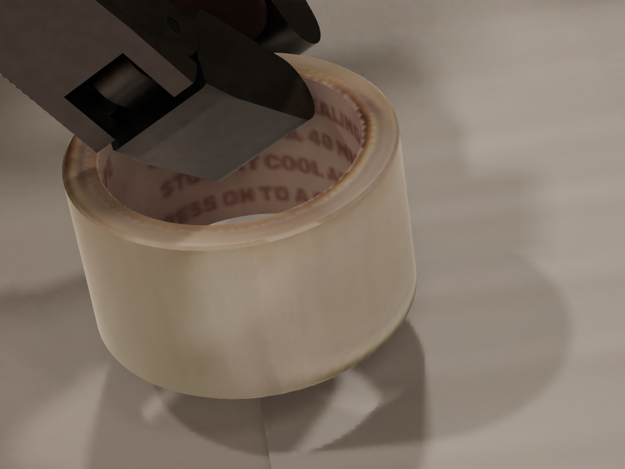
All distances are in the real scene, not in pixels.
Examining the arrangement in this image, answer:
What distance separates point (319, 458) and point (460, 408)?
0.137 ft

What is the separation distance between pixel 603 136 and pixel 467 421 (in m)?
0.142

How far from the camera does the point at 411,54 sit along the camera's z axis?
0.719m

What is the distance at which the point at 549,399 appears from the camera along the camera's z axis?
0.569m

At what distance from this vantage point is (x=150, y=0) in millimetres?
525

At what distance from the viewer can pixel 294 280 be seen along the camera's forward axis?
52.8 centimetres

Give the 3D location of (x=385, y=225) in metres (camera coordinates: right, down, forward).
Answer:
(0.019, -0.002, 0.544)

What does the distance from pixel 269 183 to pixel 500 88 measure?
121 mm

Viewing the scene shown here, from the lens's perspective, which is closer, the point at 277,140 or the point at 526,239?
the point at 277,140

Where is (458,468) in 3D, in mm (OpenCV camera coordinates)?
(38, 61, 550)

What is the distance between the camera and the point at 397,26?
0.735m

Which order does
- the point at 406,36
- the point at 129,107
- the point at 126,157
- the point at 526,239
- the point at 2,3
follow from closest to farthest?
the point at 2,3 < the point at 129,107 < the point at 126,157 < the point at 526,239 < the point at 406,36

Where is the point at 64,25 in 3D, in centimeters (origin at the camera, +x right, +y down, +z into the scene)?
(-6.0, -5.1, 51.0)

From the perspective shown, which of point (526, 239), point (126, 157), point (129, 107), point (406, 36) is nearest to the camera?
point (129, 107)

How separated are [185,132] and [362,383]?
9.0 centimetres

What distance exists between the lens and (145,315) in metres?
0.541

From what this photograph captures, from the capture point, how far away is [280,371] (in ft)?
1.784

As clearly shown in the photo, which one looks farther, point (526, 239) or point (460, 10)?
point (460, 10)

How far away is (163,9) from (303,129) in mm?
77

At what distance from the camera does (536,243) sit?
0.627 meters

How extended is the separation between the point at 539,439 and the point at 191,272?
0.106 meters

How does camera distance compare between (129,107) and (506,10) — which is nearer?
(129,107)

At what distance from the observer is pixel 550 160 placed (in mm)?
661
